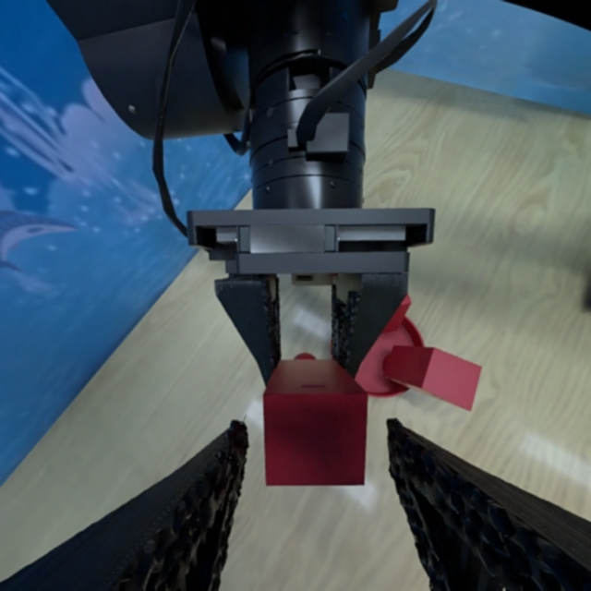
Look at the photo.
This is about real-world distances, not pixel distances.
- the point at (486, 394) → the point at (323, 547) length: 0.232m
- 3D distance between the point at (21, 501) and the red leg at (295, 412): 0.462m
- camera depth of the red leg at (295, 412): 0.071m
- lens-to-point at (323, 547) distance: 0.215m
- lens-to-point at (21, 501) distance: 0.272m
